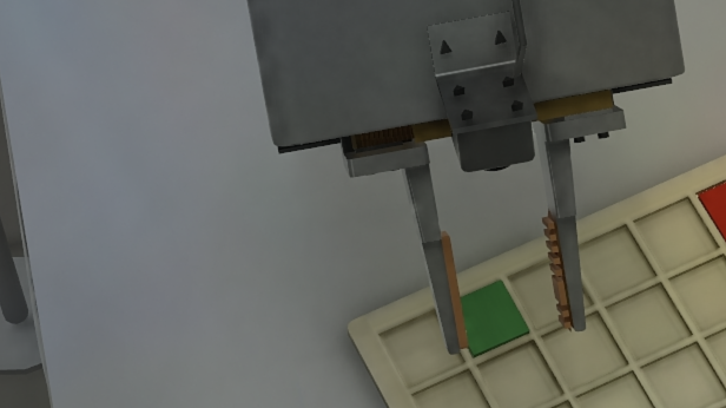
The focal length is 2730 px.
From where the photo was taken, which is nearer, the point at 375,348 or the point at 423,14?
the point at 423,14

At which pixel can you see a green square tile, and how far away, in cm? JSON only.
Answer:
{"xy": [493, 313], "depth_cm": 107.2}

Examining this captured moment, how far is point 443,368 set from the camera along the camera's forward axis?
1065mm

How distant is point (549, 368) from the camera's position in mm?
1062

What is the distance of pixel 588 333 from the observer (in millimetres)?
1071

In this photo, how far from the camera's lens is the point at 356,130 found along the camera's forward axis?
2.901 ft

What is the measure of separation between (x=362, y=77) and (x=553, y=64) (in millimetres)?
62

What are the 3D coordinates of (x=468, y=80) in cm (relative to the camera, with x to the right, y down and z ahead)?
(3.4, -4.0, 87.7)

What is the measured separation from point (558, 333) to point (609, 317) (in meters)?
0.021

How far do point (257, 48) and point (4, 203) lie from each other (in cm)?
110.1

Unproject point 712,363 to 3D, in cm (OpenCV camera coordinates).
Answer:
(13.6, 6.2, 106.0)

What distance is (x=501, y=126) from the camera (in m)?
0.856

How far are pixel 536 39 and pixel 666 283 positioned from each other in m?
0.220

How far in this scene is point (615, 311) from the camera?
1.075 meters

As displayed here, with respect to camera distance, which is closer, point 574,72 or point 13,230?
point 574,72

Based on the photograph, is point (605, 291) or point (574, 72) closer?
point (574, 72)

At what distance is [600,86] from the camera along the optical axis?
887 mm

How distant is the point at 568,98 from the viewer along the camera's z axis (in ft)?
2.931
